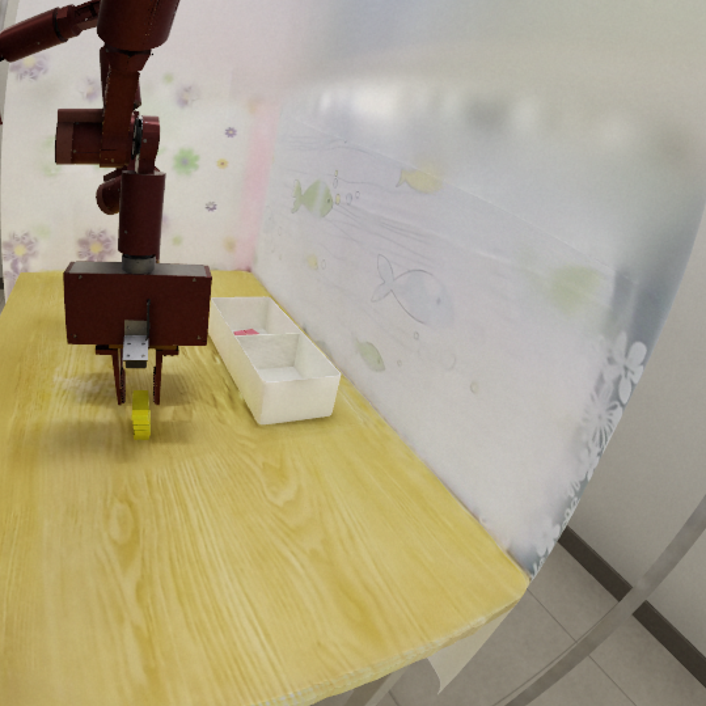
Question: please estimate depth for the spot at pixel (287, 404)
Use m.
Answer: 0.605 m

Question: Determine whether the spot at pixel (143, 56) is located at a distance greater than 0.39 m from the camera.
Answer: No

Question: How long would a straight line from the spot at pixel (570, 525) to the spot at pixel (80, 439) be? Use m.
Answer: 1.596 m

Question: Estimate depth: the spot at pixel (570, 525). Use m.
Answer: 1.461 m

